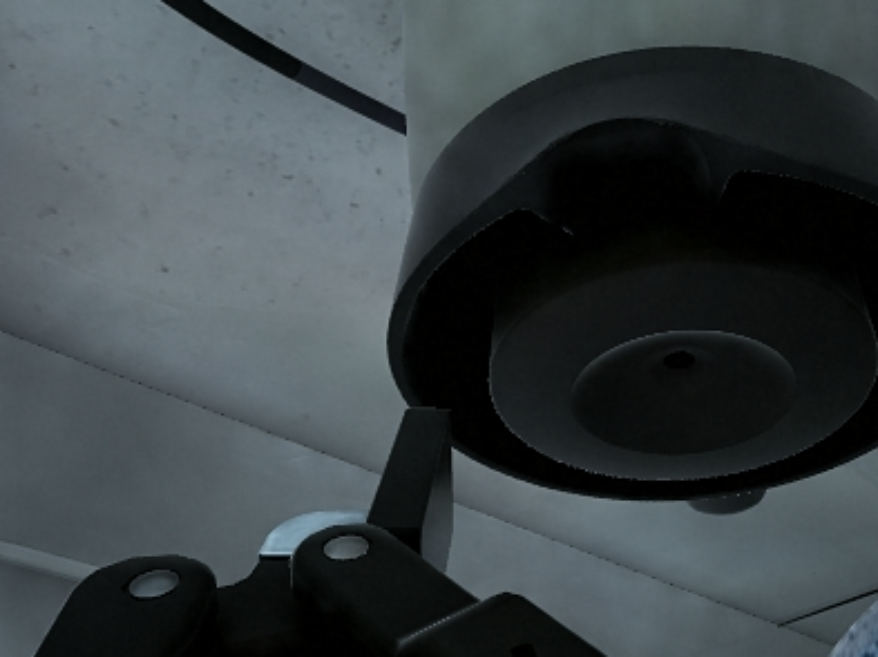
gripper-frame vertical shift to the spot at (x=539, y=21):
Up 0.067 m
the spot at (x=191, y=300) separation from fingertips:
0.380 m
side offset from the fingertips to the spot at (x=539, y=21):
Left 0.028 m
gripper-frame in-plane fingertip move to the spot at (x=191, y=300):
Left 0.202 m / down 0.071 m
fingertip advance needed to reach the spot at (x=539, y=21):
0.066 m
